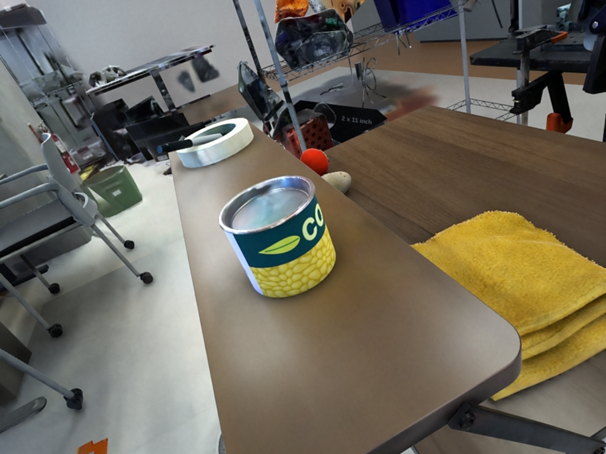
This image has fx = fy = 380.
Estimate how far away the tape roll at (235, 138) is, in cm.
54.5
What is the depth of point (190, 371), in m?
1.36
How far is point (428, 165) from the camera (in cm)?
60.2
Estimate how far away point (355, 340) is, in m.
0.20
